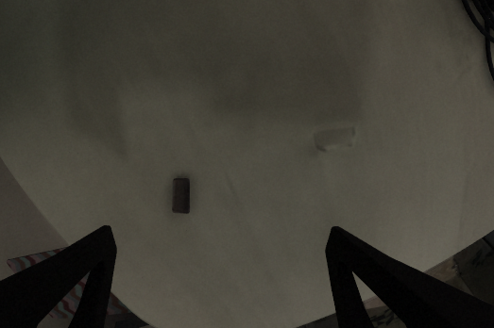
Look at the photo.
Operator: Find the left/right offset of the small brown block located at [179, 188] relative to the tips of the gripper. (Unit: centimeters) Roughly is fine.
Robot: The lateral shift required before the jaws line up with the small brown block located at [179, 188] is 2 cm left.
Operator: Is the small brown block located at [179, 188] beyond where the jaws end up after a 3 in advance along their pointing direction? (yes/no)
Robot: no
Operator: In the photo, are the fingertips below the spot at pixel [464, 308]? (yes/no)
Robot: No.
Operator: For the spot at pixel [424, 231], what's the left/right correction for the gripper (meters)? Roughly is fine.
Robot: I need to move sideways to line up with the spot at pixel [424, 231], and the move is 0.14 m right.
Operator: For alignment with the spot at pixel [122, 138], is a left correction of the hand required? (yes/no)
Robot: yes
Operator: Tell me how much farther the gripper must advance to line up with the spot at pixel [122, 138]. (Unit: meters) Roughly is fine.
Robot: Along the tool axis, the spot at pixel [122, 138] sits beyond the tool tip by 0.04 m.
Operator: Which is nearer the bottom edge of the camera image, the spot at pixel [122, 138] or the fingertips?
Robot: The fingertips are nearer the bottom of the camera image than the spot at pixel [122, 138].
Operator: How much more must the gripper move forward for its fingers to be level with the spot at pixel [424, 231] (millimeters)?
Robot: In the pointing direction, the distance still to close between the jaws and the spot at pixel [424, 231] is 40 mm.
